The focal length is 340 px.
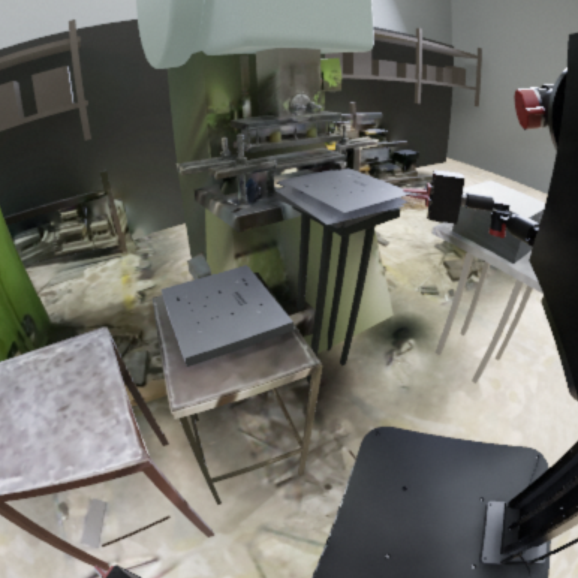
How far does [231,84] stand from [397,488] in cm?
135.3

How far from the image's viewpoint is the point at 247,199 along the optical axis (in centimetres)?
102.6

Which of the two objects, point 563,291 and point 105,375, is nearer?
point 563,291

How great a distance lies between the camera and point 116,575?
0.261 meters

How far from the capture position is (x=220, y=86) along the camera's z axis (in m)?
1.021

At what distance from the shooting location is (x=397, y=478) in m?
0.758

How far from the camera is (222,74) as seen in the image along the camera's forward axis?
3.279 feet

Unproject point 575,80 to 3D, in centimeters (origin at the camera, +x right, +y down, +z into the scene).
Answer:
(31.6, -21.2, 22.3)

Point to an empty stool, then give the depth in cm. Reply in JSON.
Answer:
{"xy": [57, 437], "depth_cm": 51.3}

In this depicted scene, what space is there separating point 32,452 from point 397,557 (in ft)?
2.632

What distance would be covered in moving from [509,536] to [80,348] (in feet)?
3.704

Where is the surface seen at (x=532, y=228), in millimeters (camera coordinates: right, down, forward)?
(594, -132, 672)

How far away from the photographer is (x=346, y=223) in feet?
2.809

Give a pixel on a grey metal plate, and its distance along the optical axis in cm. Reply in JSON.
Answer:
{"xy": [348, 187], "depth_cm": 93.5}

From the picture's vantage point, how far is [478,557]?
0.544 metres

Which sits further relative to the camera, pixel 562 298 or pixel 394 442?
pixel 394 442

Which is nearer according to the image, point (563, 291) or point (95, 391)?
point (563, 291)

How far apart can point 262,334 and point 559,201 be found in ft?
2.053

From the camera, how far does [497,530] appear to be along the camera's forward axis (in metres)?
0.578
